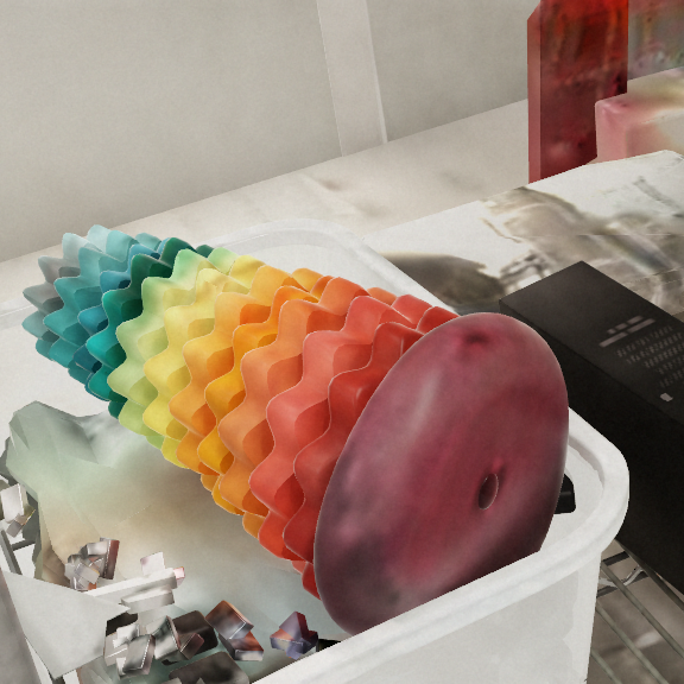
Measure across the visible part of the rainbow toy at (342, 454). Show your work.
Physical size ≈ 24.1 cm
Endpoints: (89, 394), (556, 506)
Apparent size = √((556 - 89)² + (506 - 394)²) = 480 px
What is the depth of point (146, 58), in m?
1.503
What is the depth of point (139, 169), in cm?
154.8
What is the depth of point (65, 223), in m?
1.537
